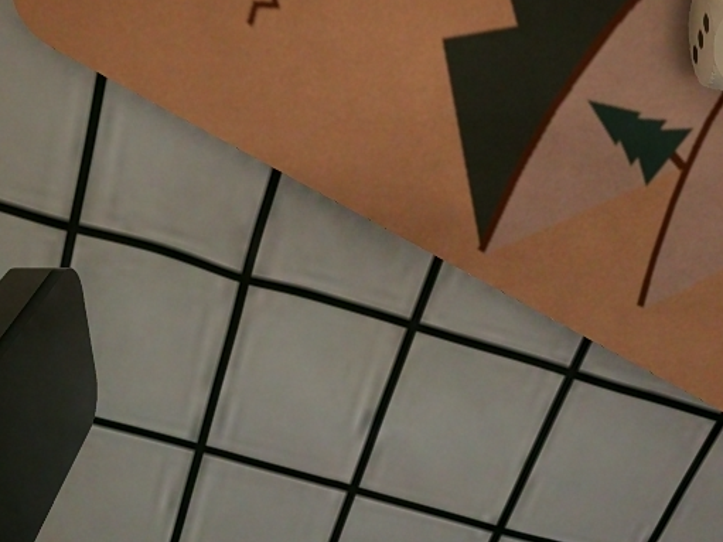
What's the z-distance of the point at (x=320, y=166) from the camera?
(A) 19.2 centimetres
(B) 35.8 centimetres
(A) 19.2 centimetres
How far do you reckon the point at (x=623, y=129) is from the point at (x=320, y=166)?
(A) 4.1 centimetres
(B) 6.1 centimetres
(B) 6.1 centimetres
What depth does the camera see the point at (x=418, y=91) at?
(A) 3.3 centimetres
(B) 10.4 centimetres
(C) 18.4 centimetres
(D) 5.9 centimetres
(C) 18.4 centimetres
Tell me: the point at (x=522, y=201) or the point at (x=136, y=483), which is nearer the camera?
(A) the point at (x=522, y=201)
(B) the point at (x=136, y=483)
(A) the point at (x=522, y=201)
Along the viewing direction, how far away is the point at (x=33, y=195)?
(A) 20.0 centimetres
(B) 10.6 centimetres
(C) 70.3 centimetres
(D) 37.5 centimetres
(A) 20.0 centimetres
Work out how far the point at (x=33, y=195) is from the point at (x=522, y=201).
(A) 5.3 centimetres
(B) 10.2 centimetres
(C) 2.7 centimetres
(B) 10.2 centimetres
